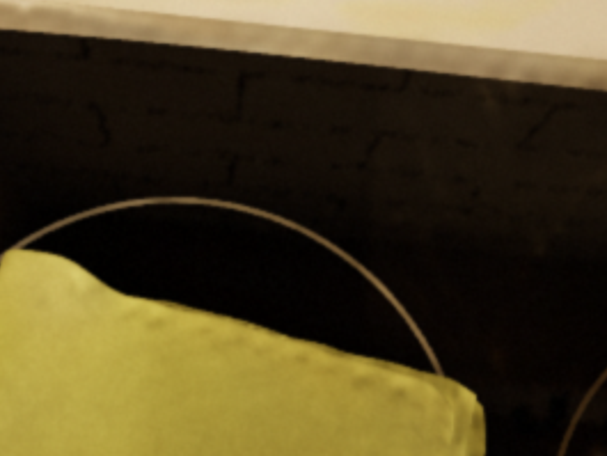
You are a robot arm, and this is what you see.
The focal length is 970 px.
**Question:** For this image, determine the depth of the surface at [186, 209]. Report lengths in cm. Format: JSON
**Answer:** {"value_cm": 18.1}

**Question:** The surface at [156, 438] is how far from the camera? Report lengths in cm. Format: JSON
**Answer:** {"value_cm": 16.2}

**Question:** Work out how far the surface at [326, 317] is from the camera's viewpoint. Report lengths in cm. Format: JSON
**Answer:** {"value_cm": 17.9}

**Question:** How far does the surface at [388, 152] lie from the point of view of this shot? Report lengths in cm. Format: JSON
**Answer:** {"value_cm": 18.9}

**Question:** What's the length of the vector from the surface at [19, 161] to the surface at [124, 106]? Report lengths in cm. Format: JSON
**Answer:** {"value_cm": 2.2}

**Question:** From where this photo was taken, how far away is the surface at [24, 10]? Report lengths in cm. Format: JSON
**Answer:** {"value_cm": 18.8}

